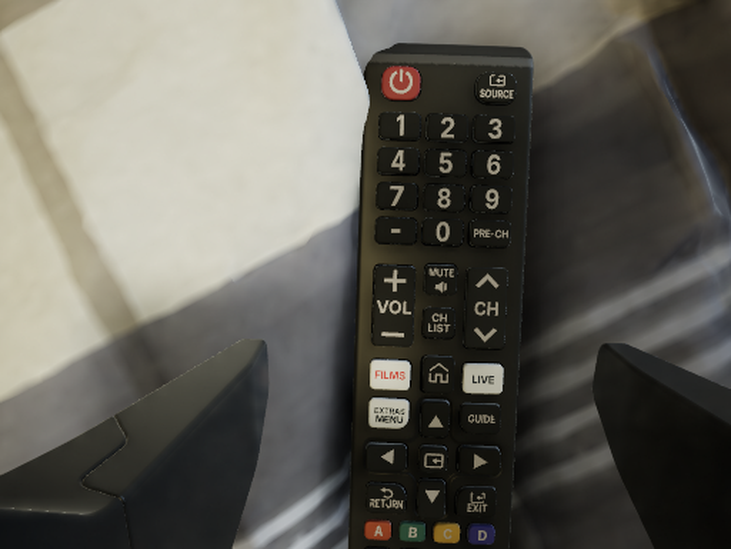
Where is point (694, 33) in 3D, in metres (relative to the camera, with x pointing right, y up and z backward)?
(0.077, 0.057, -0.145)

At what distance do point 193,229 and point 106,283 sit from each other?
0.024 m

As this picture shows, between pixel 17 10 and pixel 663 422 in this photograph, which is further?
pixel 17 10

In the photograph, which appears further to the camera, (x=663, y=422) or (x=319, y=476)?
(x=319, y=476)

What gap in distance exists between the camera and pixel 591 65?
160mm

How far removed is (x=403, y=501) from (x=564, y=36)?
0.422 feet

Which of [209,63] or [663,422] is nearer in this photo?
[663,422]

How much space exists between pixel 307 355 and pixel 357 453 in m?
0.029

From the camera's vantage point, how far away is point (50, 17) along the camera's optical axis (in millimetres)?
139

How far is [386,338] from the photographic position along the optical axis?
0.156 meters

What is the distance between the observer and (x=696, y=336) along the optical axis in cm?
15.3

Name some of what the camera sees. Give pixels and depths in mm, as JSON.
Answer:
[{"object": "black remote", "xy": [423, 133], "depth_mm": 154}]

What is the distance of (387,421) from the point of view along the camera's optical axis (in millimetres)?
158

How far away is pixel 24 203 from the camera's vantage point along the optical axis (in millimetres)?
144

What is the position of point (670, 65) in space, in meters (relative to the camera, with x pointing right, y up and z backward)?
(0.076, 0.052, -0.153)

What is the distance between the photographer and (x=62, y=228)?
0.143 metres

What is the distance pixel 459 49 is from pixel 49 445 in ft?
0.459

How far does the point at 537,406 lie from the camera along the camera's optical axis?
16.5cm
